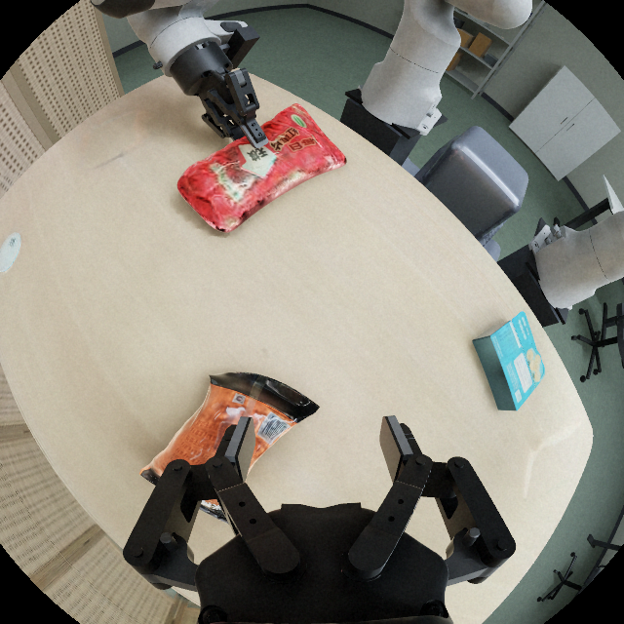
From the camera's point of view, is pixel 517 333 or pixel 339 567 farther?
pixel 517 333

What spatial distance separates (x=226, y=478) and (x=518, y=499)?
50.6cm

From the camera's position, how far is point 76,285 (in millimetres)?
253

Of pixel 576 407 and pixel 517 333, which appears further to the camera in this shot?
pixel 576 407

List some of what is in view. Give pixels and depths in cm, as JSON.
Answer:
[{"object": "red snack bag", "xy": [246, 175], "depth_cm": 28.6}, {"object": "blue food package", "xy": [500, 354], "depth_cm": 29.1}, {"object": "white round disc", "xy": [17, 243], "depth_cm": 23.7}]

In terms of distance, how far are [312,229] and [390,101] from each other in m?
0.329

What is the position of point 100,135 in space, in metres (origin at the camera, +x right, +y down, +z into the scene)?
(-0.397, -0.332, 0.312)

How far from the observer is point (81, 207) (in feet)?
0.908

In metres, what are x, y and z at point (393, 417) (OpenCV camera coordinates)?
(0.047, 0.061, 0.141)

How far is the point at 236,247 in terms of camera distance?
30.3cm

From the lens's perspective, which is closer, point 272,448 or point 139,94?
point 272,448

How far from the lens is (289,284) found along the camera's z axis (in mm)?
303

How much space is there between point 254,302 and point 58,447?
1.085 ft

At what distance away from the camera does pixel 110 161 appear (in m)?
0.302

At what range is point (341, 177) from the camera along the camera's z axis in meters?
0.357

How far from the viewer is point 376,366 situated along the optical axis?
0.978 feet

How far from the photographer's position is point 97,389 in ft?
0.761

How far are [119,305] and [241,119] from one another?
0.267m
